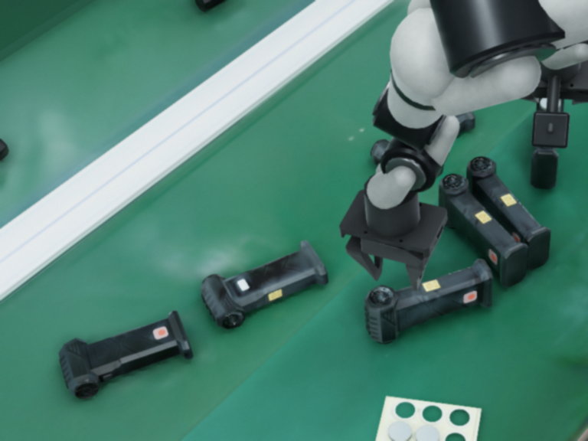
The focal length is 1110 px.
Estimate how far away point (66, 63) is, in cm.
182.9
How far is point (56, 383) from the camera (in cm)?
136.8
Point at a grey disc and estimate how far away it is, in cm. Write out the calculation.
Location: (401, 432)
Edge pixels: (388, 431), (411, 431)
Apparent size = 411 - 388 = 23 px
Physical size ≈ 2.6 cm
Distance = focal length * physical size / apparent size = 1110 * 2.6 / 23 = 125.5 cm
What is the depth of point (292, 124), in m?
1.661
